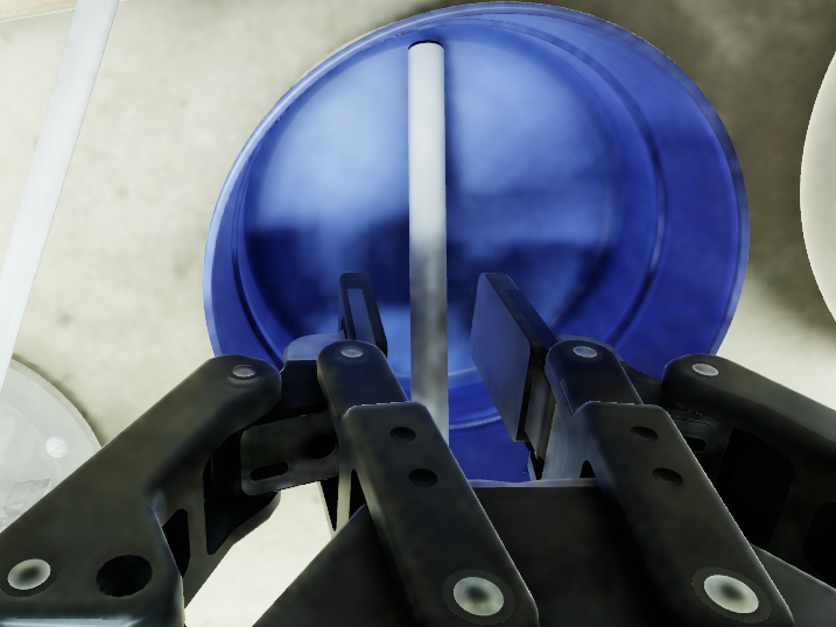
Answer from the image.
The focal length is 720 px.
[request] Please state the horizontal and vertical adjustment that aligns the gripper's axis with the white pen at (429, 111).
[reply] 0.1 centimetres right, 4.4 centimetres up.
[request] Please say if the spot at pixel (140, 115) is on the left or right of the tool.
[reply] Left.
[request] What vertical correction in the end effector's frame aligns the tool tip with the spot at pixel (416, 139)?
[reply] 3.8 centimetres up.
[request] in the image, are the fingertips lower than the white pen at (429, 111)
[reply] Yes.
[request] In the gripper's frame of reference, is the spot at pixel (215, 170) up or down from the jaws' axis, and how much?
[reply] 2.7 centimetres up.
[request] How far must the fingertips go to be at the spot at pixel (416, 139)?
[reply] Approx. 3.9 centimetres.
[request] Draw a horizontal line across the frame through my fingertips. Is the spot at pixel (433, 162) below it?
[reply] No.
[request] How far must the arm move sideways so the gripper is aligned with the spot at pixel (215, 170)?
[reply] 4.8 centimetres left.
